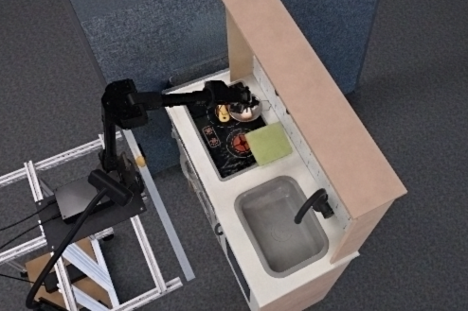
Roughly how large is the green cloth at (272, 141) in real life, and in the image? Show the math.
Actual span ≈ 10.8 cm
Endpoints: (251, 151), (286, 136)
Span in pixels = √((286 - 251)² + (151 - 136)²) = 38 px
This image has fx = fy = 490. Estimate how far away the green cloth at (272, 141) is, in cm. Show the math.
Distance from the camera = focal length × actual span / span in pixels = 490 × 10.8 / 38 = 139.3 cm
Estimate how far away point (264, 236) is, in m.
1.321
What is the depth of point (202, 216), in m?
1.966
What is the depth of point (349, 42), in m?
1.971
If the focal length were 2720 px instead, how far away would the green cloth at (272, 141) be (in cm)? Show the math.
Distance from the camera = focal length × actual span / span in pixels = 2720 × 10.8 / 38 = 773.1 cm
